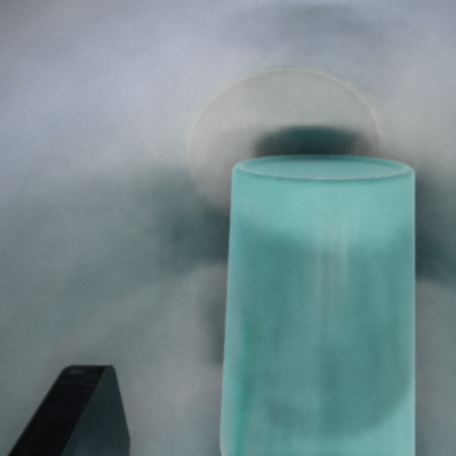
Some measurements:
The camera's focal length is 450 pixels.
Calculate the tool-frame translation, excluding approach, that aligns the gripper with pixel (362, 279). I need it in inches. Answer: 0.3 right; 0.6 up
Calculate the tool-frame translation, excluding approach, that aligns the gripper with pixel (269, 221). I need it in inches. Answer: 0.3 left; 1.0 up
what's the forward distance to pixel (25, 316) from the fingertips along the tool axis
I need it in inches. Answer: 0.8
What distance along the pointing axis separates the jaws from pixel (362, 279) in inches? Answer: 0.3
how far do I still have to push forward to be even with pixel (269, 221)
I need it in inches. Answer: 0.5
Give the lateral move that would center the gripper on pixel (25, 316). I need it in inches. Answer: 2.5 left
